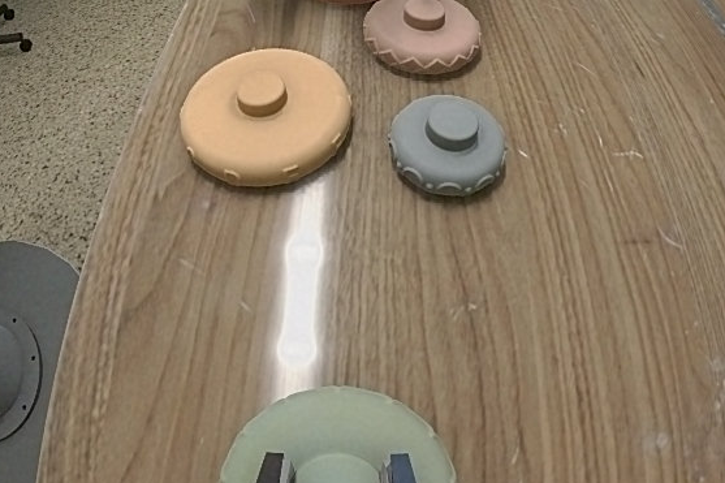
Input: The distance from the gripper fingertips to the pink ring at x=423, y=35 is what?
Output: 245mm
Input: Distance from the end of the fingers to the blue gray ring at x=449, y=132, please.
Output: 164mm
